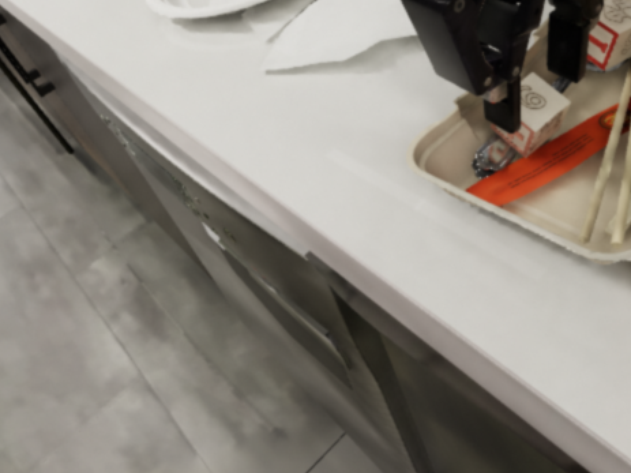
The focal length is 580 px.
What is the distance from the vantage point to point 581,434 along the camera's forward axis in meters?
0.246

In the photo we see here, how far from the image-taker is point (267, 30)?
0.534m

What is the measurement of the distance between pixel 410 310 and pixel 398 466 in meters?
0.571

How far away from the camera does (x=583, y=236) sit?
0.249 meters

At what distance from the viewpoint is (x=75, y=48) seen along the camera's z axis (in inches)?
24.58

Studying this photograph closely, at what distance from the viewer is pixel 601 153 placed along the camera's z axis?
321 mm

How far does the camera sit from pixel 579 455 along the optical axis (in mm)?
263

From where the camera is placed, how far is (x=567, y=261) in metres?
0.291

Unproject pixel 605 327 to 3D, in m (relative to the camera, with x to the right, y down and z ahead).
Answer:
(0.137, 0.043, 0.263)

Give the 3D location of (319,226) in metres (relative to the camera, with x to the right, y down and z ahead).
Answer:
(0.004, -0.007, 0.358)

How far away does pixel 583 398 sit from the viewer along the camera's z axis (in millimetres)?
247

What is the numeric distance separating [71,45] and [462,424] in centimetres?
54.3

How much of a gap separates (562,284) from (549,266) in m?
0.012

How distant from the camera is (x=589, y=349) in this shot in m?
0.260

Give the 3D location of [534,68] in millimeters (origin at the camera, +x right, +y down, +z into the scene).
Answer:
(145, -111, 361)

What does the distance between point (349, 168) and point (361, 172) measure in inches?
0.41

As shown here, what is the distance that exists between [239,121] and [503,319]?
0.264m

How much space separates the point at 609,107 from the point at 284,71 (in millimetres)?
261
